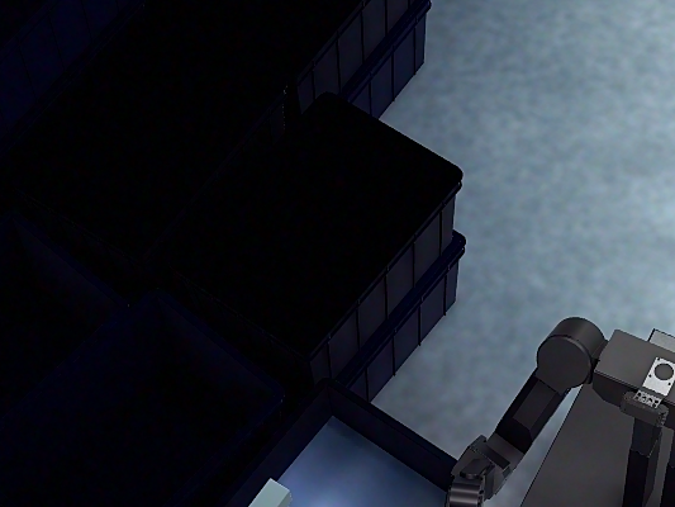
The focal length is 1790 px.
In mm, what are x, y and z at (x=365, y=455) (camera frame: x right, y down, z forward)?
(68, 490, 4340)

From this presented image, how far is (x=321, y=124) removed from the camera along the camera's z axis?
4.686 meters

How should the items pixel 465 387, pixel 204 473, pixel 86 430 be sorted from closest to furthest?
pixel 204 473 < pixel 86 430 < pixel 465 387

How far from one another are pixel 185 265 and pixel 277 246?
0.238 meters

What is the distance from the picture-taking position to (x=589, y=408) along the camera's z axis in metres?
4.652

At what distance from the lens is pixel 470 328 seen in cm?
507.8

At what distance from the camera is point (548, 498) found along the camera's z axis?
14.872 ft

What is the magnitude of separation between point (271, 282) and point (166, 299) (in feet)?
0.874

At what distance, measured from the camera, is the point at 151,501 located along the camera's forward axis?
4.525m

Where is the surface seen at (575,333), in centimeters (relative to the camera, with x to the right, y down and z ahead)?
(49.6, 16.8, 373.0)

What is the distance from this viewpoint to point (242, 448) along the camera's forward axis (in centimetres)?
432.9

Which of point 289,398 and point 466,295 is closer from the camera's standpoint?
point 289,398

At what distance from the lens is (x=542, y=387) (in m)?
3.795

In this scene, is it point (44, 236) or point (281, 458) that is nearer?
point (281, 458)

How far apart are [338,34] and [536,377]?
1459mm

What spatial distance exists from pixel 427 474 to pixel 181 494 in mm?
592

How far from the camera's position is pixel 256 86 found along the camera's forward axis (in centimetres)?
476.8

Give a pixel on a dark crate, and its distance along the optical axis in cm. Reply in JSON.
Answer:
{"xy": [272, 467], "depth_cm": 427.2}
